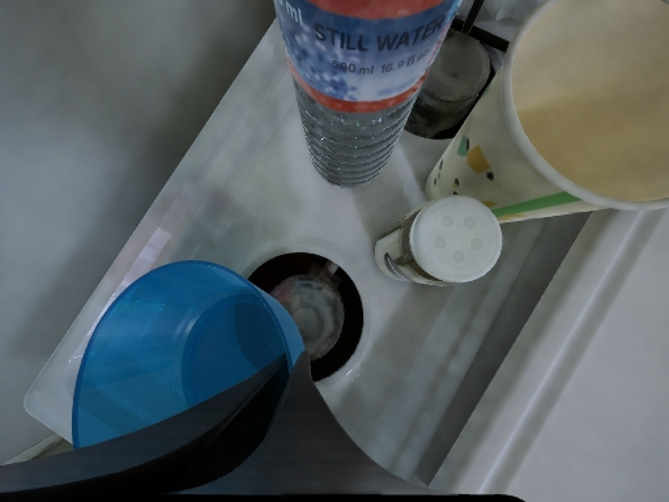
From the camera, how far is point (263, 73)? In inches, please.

7.1 in or so.

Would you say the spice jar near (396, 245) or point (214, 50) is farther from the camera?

point (214, 50)

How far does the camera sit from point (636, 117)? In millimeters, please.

It's roughly 110 mm from the lens.

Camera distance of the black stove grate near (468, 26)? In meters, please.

It's roughly 0.171 m from the lens.

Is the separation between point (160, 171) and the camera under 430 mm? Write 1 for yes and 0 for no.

1

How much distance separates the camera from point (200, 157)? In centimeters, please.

Somewhere near 17.2 cm.

